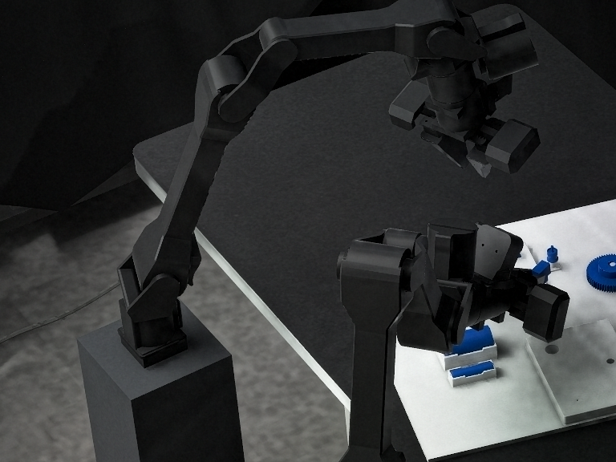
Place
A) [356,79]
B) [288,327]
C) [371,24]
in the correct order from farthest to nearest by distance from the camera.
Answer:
[356,79] → [288,327] → [371,24]

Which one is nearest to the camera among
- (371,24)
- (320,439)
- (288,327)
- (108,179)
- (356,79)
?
(371,24)

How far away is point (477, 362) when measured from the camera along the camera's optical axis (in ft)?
12.804

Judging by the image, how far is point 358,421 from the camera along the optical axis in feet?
11.592

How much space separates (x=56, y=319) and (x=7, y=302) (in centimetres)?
10.4

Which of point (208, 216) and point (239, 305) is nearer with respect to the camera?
point (208, 216)

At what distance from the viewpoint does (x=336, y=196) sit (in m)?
4.186

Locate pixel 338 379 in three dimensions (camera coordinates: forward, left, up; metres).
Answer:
(3.909, -0.037, -0.178)

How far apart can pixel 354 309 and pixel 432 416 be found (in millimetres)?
386

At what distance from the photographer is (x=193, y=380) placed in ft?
12.965

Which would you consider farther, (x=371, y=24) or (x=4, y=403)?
(x=4, y=403)

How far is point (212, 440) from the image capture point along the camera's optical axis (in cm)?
402.3

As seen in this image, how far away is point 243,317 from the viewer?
532.8 centimetres

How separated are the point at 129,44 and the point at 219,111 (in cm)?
158.8

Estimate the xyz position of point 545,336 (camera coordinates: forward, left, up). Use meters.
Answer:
(3.808, -0.278, -0.123)

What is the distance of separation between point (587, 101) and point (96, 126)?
1272 millimetres

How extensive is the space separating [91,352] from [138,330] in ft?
0.273

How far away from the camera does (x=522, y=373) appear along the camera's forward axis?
388.3 cm

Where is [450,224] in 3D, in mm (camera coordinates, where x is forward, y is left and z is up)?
(3757, -164, 8)

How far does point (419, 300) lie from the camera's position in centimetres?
362.8

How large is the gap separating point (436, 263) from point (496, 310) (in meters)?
0.126

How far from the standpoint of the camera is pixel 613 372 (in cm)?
385.1
